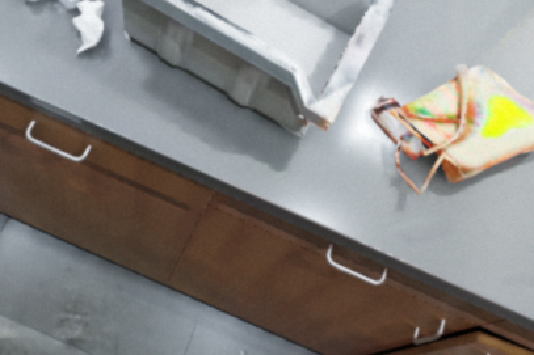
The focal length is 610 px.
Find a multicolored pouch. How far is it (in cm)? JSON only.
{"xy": [501, 119], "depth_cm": 92.1}
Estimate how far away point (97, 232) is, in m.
1.439
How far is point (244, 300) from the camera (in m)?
1.468
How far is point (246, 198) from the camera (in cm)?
90.2
